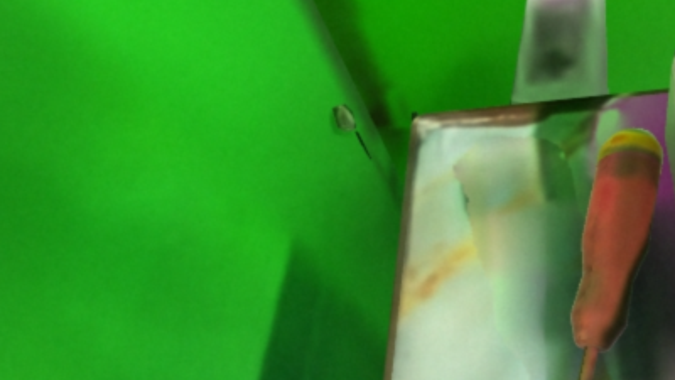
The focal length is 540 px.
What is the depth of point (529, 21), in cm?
63.3
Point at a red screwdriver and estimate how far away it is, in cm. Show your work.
Position in the image: (606, 301)
Edges: (572, 310), (627, 320)
Size in pixels = sqrt((627 - 572)^2 + (320 - 310)^2) = 56 px
Physical size: about 2.1 cm
Distance = focal length * physical size / size in pixels = 540 * 2.1 / 56 = 20.2 cm
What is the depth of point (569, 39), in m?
0.613
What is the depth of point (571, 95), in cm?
58.3
